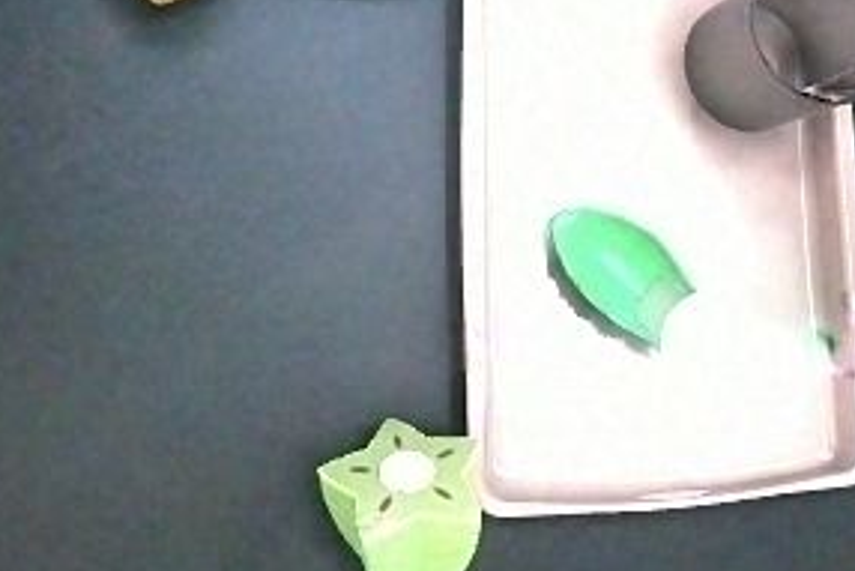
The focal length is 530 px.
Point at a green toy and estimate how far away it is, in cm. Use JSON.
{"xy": [414, 542], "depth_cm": 13.9}
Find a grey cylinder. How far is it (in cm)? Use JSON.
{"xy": [844, 10], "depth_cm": 19.1}
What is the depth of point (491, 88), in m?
0.193
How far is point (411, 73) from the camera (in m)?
0.192
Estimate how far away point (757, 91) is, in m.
0.178
